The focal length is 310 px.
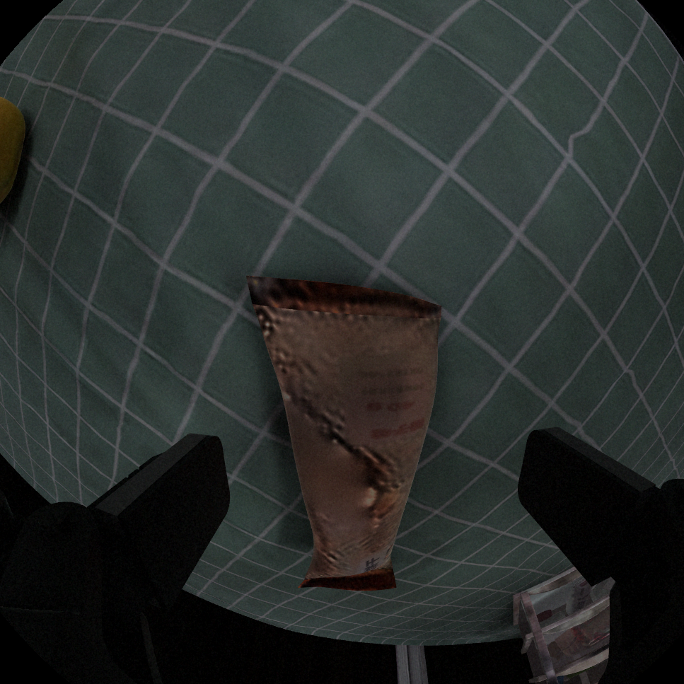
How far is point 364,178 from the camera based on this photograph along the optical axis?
102 millimetres

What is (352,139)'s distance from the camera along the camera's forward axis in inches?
3.79

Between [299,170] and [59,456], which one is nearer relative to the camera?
[299,170]

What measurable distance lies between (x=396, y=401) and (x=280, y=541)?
156 mm

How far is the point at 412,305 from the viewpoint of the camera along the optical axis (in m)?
0.105

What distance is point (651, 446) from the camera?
0.153m

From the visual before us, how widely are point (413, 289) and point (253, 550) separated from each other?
0.219 m

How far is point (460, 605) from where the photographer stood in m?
0.243

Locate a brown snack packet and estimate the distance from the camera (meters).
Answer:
[344, 463], 0.111 meters

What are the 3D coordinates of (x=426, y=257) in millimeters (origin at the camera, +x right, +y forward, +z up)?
(32, 112, 32)

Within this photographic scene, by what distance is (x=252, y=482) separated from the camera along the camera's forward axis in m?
0.163

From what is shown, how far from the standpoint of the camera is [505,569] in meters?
0.210

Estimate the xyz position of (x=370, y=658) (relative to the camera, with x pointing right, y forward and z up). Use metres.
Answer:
(0.046, 0.346, -0.583)

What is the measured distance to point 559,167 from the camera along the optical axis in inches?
3.73

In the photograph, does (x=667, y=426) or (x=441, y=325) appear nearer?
(x=441, y=325)

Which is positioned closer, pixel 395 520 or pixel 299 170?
pixel 299 170

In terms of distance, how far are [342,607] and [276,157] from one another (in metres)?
0.377

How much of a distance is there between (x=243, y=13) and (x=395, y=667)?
81.2cm
